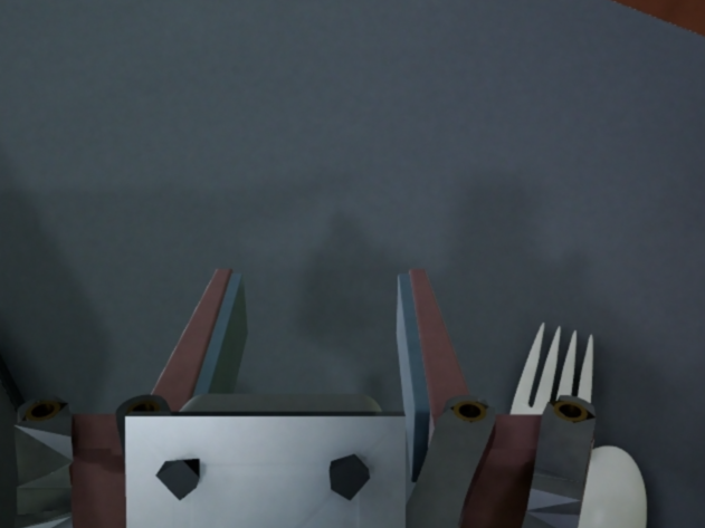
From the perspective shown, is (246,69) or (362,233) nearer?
(362,233)

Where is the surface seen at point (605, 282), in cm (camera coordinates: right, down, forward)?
(9.6, 0.7, 28.3)

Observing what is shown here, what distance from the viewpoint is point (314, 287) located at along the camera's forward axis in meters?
0.300

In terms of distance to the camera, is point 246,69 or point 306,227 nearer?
point 306,227

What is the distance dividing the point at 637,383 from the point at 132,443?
0.783 ft

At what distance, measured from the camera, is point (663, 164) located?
11.46 inches

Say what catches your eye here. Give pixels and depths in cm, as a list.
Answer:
- white plastic fork [520, 400]: 26.6 cm

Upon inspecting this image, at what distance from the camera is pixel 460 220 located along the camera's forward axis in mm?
298

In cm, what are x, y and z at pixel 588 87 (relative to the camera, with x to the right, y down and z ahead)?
(9.6, -7.2, 30.4)

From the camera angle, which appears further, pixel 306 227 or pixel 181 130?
pixel 181 130

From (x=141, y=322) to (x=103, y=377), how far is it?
27 mm

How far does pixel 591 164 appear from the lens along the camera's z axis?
0.296 meters

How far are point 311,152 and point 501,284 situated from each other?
97 mm

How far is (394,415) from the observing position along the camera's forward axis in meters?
0.072

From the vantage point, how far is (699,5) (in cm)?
109.2

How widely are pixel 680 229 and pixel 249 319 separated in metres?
0.172

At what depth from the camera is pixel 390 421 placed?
2.82 inches

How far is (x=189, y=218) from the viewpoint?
31.6cm
